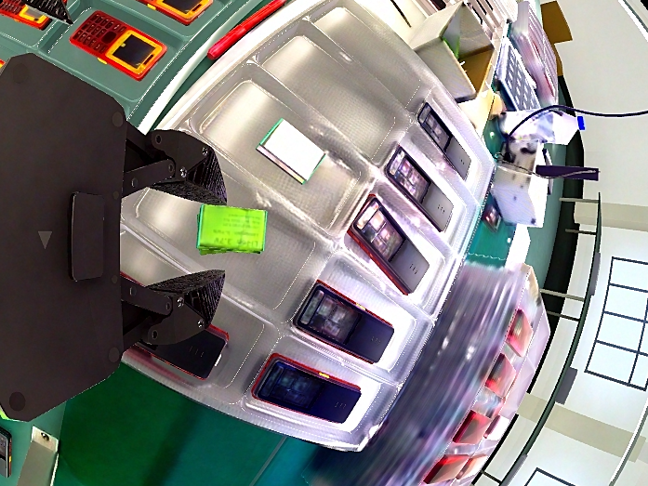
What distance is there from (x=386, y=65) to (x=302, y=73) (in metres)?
0.124

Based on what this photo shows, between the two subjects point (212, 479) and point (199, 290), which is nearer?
point (199, 290)

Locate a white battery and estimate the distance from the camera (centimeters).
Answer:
(290, 138), 24.4 centimeters

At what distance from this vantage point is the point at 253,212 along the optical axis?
8.90 inches

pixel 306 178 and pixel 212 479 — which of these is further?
pixel 212 479

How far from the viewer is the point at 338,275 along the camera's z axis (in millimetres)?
281

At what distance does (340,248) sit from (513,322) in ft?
0.851

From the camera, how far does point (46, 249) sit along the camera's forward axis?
0.040 meters

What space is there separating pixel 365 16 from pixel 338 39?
0.062 metres

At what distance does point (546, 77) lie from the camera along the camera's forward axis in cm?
67.1

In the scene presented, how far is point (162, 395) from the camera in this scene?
0.845 ft

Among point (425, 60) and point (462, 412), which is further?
point (425, 60)

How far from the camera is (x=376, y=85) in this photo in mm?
283

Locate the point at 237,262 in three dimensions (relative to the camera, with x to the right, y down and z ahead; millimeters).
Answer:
(-76, 17, 237)

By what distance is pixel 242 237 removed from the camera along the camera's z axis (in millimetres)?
222

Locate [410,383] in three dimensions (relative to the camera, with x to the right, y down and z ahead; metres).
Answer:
(0.127, 0.204, 0.358)

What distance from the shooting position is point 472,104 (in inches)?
19.07

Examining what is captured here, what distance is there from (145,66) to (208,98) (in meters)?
0.099
